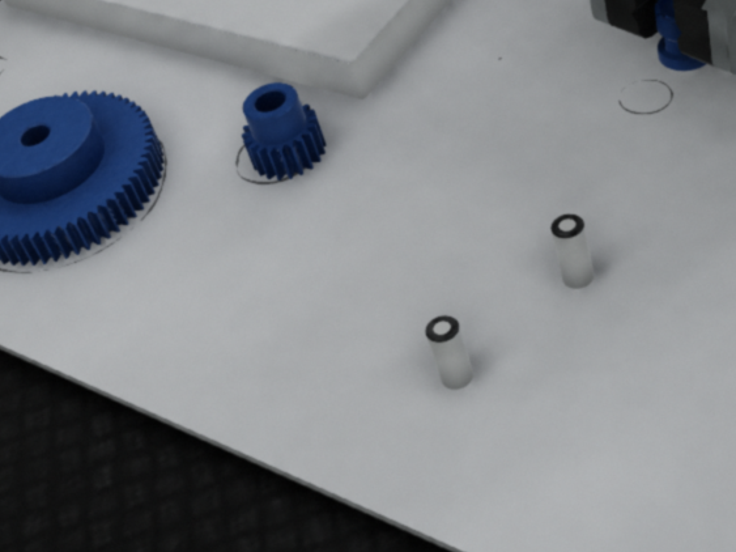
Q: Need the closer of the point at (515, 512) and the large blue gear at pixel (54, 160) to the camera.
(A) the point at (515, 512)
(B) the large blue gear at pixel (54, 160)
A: A
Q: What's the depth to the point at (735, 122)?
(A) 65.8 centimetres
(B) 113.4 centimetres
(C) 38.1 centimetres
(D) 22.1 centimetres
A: C
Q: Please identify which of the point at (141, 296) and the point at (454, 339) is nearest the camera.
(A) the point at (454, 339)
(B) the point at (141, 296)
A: A
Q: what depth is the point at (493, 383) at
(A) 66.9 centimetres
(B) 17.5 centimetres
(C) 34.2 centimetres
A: C
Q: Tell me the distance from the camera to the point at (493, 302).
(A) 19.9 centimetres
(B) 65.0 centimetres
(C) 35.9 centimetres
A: C
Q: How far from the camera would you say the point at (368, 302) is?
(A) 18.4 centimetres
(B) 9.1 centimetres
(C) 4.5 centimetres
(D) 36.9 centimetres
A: D
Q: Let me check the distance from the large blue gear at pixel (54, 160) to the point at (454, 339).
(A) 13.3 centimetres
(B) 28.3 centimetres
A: A
